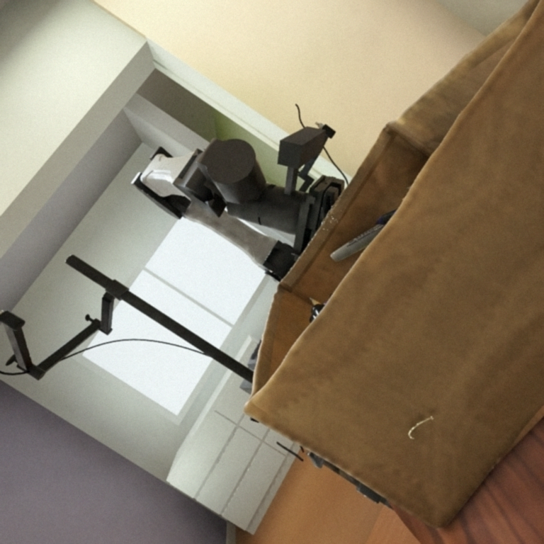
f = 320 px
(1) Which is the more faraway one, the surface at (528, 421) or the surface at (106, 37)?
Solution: the surface at (106, 37)
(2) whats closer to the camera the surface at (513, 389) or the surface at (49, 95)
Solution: the surface at (513, 389)
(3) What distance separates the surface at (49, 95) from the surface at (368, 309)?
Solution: approximately 186.3 centimetres
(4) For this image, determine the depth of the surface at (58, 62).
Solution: approximately 147.6 centimetres
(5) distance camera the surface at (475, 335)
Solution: approximately 12.6 centimetres
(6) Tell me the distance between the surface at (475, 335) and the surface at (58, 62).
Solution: approximately 197.1 centimetres
